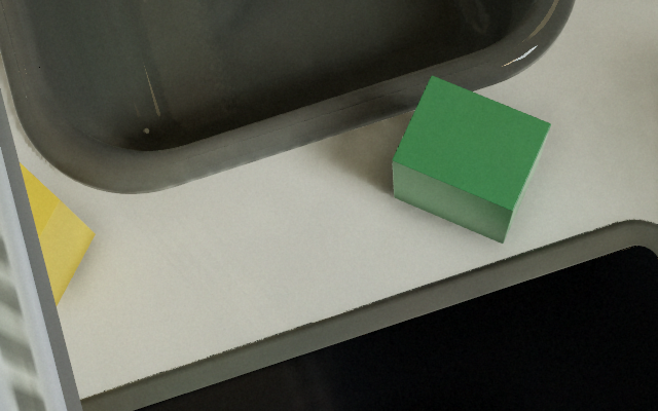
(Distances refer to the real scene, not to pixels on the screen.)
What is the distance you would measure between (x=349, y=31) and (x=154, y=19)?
0.071m

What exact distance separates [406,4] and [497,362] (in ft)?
0.506

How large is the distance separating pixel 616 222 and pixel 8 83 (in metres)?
0.189

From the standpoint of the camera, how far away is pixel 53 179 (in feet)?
1.260

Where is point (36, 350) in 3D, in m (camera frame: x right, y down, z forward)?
(-0.023, 0.011, 0.099)

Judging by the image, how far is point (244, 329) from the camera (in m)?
0.368

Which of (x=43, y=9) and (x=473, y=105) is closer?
(x=473, y=105)

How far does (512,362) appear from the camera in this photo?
0.358 metres

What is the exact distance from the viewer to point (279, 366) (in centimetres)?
36.1

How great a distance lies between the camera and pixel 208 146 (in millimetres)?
377

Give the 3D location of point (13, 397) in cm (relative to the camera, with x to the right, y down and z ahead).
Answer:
(-2.2, 1.3, 8.8)

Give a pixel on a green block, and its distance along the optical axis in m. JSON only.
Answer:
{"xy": [468, 170], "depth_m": 0.336}

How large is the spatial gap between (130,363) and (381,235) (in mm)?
83

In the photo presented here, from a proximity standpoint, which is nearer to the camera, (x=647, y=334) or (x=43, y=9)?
(x=647, y=334)

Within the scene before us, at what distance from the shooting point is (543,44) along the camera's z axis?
380 millimetres

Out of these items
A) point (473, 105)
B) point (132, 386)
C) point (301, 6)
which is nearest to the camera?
point (473, 105)

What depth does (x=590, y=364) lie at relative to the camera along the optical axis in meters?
0.356

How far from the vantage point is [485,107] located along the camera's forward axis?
0.340 meters
